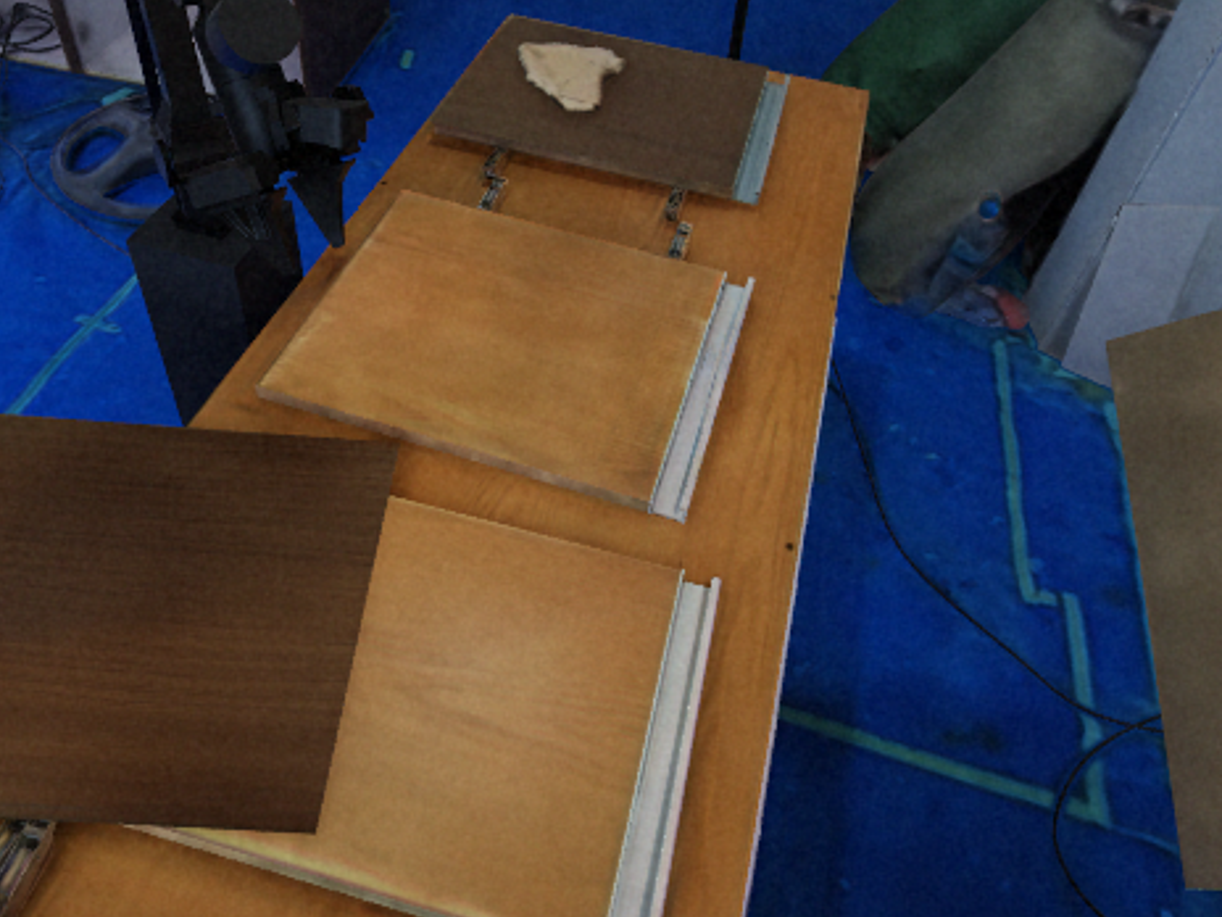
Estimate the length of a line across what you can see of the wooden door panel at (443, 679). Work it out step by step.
Actual size ≈ 32.1 cm
Opposite edges: (386, 906), (484, 519)
Size in the image = √((484 − 386)² + (906 − 519)²) = 399 px
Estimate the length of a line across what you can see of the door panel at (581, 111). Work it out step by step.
Actual size ≈ 46.2 cm
Opposite edges: (456, 82), (771, 155)
Size in the image = √((771 − 456)² + (155 − 82)²) = 323 px
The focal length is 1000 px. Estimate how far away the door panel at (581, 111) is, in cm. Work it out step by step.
Depth = focal length × actual size / size in the image = 1000 × 46.2 / 323 = 143.0 cm
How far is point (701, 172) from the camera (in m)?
1.321
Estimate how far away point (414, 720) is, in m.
0.762
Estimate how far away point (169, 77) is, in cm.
104.8
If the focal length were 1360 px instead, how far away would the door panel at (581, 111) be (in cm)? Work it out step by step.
Depth = focal length × actual size / size in the image = 1360 × 46.2 / 323 = 194.5 cm
